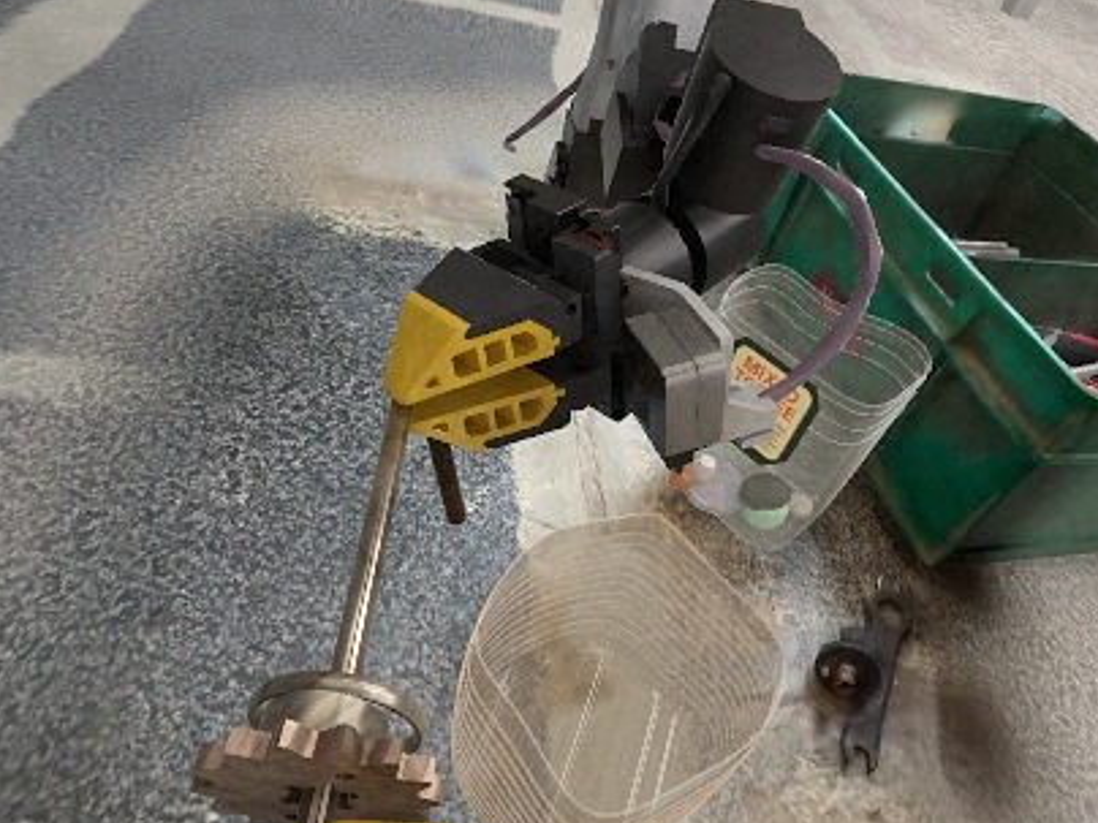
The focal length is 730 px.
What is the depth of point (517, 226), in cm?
31.3
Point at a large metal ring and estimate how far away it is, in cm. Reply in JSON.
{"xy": [368, 691], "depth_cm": 19.1}
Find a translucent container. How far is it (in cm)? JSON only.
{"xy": [607, 615], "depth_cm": 42.4}
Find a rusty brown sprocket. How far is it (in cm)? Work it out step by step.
Location: (256, 767)
Edges: (193, 770), (445, 783)
Size in pixels = sqrt((445 - 193)^2 + (783 - 770)^2) = 252 px
Physical size ≈ 5.8 cm
Distance = focal length * physical size / size in pixels = 730 * 5.8 / 252 = 16.8 cm
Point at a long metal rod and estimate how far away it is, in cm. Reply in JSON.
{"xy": [349, 658], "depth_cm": 20.0}
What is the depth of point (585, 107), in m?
0.535
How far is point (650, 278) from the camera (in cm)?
28.9
